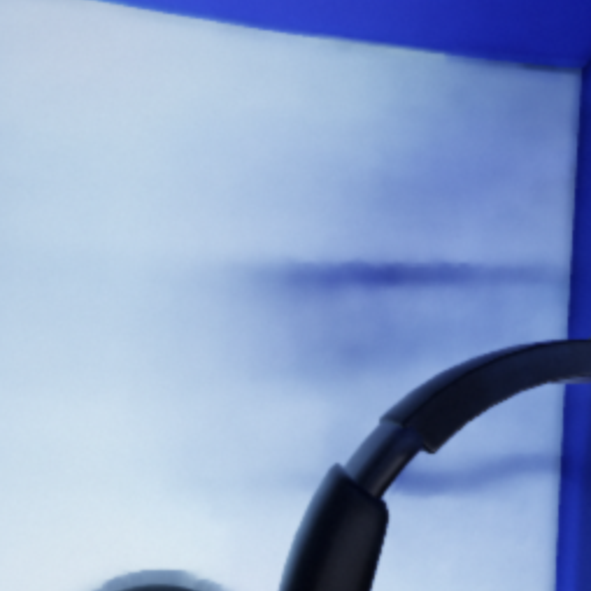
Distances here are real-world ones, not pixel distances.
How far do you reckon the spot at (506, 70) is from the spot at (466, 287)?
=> 18.0 cm
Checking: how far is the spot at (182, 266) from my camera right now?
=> 28.5 cm
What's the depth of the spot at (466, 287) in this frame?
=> 28.3 cm
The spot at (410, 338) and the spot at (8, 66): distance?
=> 34.0 cm
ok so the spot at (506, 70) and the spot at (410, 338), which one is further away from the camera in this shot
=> The spot at (506, 70)
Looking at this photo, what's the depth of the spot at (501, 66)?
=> 33.9 cm
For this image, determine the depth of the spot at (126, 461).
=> 24.2 cm
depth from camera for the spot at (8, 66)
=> 32.4 cm
